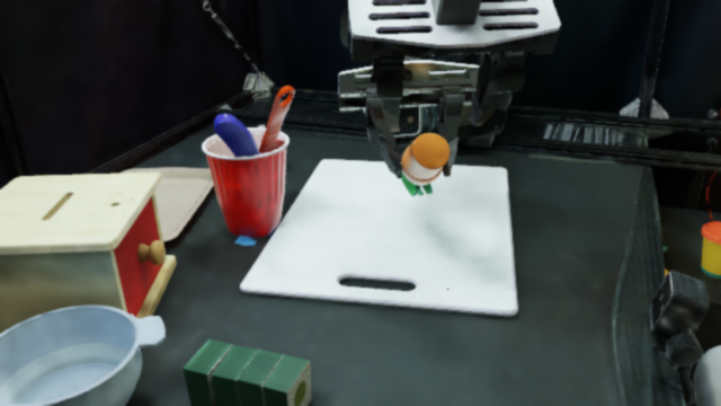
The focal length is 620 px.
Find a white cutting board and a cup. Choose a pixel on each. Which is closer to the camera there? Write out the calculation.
White cutting board: pixel (472, 202), depth ≈ 79.3 cm
Cup: pixel (236, 185), depth ≈ 68.9 cm
Compare the depths: 68.9 < 79.3
Closer: cup
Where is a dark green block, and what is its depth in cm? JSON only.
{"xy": [294, 381], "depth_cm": 45.1}
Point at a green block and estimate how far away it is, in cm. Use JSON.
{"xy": [227, 374], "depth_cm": 46.1}
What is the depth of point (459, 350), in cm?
54.0
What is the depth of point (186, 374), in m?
0.47
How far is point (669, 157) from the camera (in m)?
0.90
